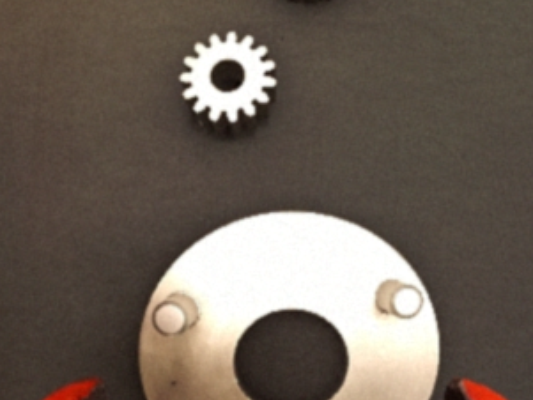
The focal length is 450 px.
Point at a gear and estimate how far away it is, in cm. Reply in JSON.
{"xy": [231, 105], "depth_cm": 18.9}
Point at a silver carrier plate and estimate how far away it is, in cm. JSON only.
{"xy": [222, 287], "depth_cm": 18.8}
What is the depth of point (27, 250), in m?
0.20
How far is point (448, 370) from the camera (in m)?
0.19
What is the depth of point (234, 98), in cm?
19.0
